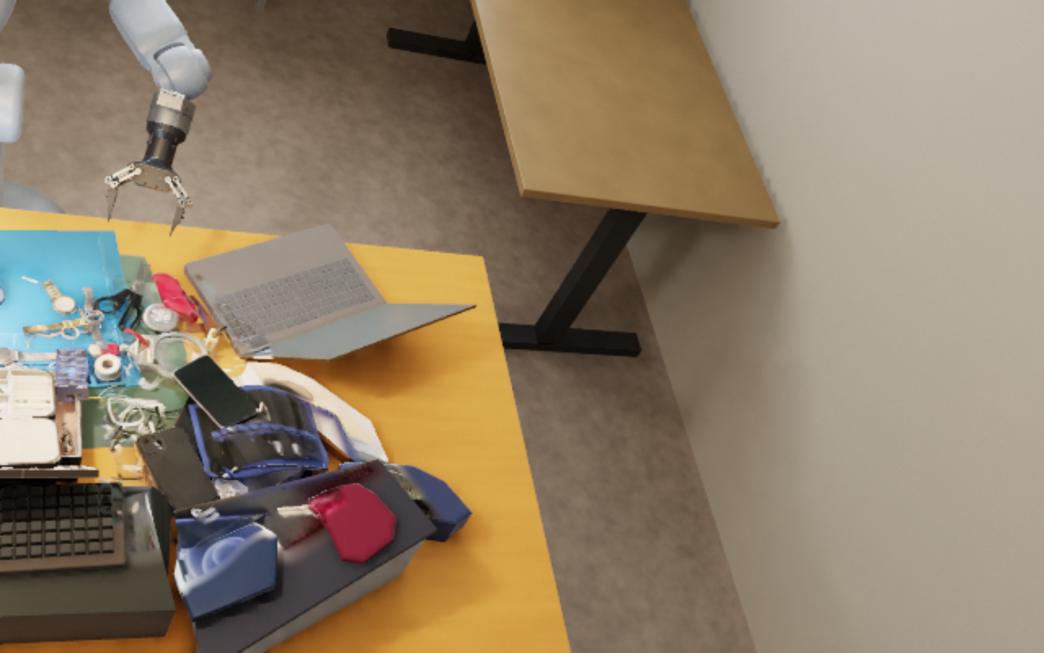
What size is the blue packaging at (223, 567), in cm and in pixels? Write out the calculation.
Real size ≈ 15.4 cm
Opposite edges: (176, 583), (277, 549)
Apparent size = √((277 - 176)² + (583 - 549)²) = 107 px
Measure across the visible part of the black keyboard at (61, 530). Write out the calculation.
Real size ≈ 13.2 cm
Opposite edges: (60, 484), (63, 571)
Apparent size = √((63 - 60)² + (571 - 484)²) = 87 px
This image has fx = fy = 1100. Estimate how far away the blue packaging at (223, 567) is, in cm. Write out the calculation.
Distance = focal length × real size / apparent size = 1100 × 15.4 / 107 = 158.3 cm
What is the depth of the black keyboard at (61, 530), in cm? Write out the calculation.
Distance = focal length × real size / apparent size = 1100 × 13.2 / 87 = 166.9 cm
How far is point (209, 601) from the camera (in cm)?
162.5
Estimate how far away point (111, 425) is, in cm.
185.1
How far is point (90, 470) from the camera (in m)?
1.555
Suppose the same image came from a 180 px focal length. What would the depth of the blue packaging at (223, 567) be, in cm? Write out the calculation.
Distance = focal length × real size / apparent size = 180 × 15.4 / 107 = 25.9 cm
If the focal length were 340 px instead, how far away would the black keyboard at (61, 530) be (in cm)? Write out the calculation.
Distance = focal length × real size / apparent size = 340 × 13.2 / 87 = 51.6 cm
